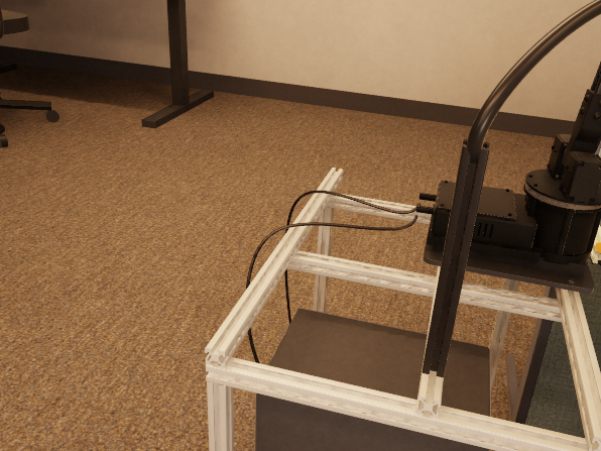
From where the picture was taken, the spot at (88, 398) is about 1179 millimeters away.
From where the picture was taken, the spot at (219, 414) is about 573 millimeters away.
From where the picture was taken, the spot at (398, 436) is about 576 millimeters away.
